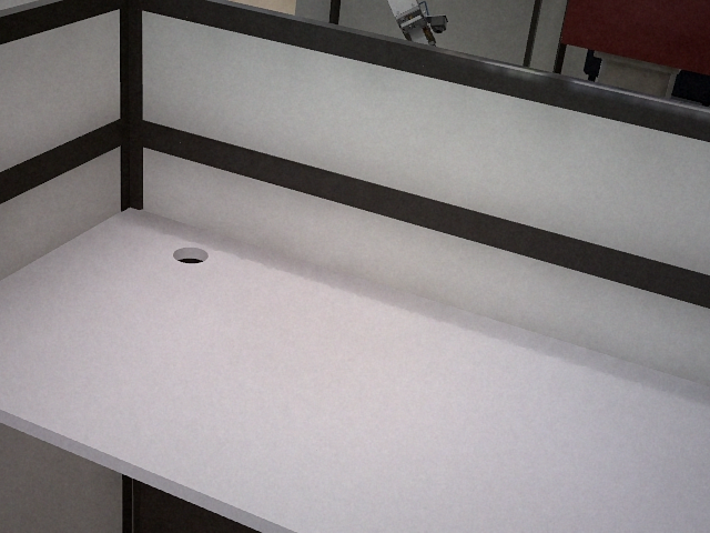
The range from the camera to the surface at (604, 79) is 1.78 metres.
The distance between the lens and the surface at (622, 9) is 1.70 metres.
The distance from the surface at (637, 80) to the surface at (604, 79) is 0.06 metres.
The distance of the surface at (597, 24) from the surface at (676, 24) is about 0.13 metres.
